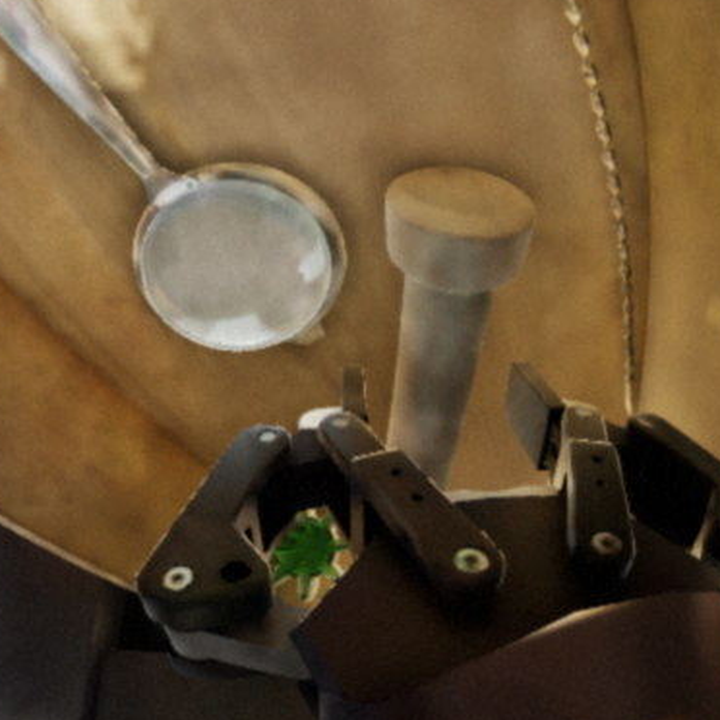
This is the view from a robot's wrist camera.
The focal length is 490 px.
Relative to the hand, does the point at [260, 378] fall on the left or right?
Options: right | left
left
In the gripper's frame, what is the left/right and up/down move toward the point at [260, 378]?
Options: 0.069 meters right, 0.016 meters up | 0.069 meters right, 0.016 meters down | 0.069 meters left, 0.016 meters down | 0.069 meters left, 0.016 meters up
0.069 meters left, 0.016 meters down
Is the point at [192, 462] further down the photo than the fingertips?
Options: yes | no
yes
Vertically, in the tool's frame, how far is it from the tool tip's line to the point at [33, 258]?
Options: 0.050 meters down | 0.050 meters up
0.050 meters up
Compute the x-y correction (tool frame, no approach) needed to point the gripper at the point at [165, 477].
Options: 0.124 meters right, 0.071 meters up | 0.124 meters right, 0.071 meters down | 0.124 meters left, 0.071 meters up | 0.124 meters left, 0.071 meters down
0.124 meters left, 0.071 meters down
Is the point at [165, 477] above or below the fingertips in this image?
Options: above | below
below
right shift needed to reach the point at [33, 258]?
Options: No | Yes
No
